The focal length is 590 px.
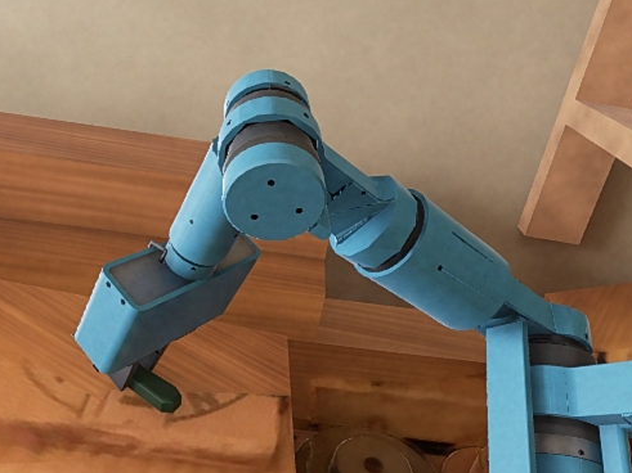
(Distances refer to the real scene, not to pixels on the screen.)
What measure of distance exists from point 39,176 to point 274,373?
20.83 inches

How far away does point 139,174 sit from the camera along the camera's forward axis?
0.895 m

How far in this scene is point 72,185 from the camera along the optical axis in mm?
895

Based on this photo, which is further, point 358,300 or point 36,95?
point 358,300

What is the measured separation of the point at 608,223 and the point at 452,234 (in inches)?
43.77

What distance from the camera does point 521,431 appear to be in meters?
0.414

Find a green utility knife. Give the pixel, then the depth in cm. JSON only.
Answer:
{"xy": [155, 393], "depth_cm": 51.6}

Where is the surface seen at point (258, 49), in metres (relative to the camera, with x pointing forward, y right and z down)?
(1.197, -0.120, -0.384)

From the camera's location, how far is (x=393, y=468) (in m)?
0.629

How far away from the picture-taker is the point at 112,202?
0.912m

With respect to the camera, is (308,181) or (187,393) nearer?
(308,181)

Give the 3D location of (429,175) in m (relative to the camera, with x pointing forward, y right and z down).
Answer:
(1.309, 0.247, -0.135)

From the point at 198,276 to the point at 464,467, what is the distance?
1.370 ft

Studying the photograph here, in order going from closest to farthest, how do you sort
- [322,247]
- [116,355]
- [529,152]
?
[116,355], [322,247], [529,152]

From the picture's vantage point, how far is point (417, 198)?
1.312ft

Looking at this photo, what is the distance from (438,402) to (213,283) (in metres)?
0.448

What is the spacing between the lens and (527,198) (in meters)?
1.331

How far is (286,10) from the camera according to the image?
1165 mm
